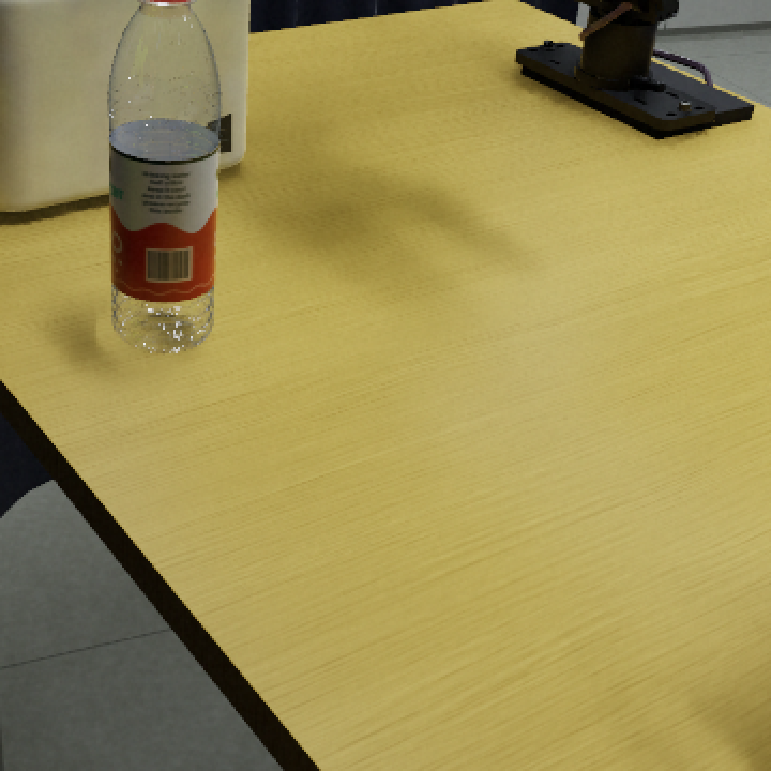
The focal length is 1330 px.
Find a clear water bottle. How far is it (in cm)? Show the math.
Location: (159, 93)
Edge pixels: (109, 176), (217, 176)
Apparent span = 217 − 109 = 108 px
True span ≈ 6.0 cm
Depth = focal length × true span ÷ apparent span = 1330 × 6.0 ÷ 108 = 73.9 cm
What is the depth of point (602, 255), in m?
0.950
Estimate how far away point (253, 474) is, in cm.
69.9
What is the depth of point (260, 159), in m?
1.053
